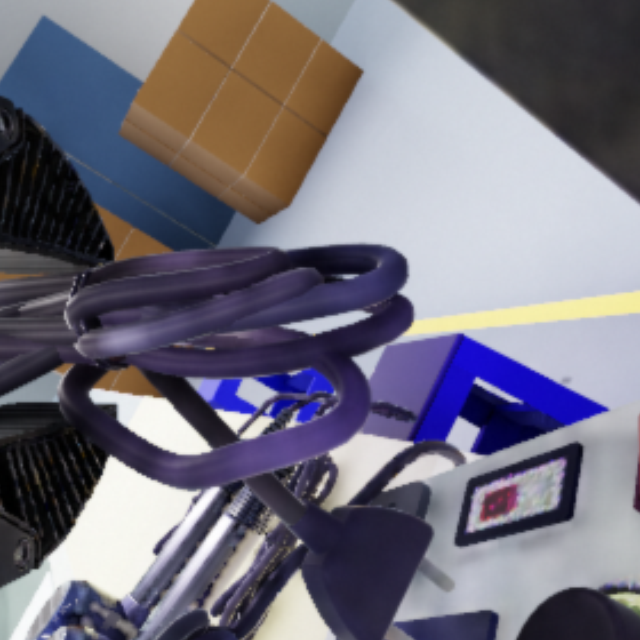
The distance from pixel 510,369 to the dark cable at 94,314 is 43 inches.
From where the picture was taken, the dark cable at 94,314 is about 7 inches away.
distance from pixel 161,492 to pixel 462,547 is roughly 30 inches
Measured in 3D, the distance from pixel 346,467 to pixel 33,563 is 16 inches.
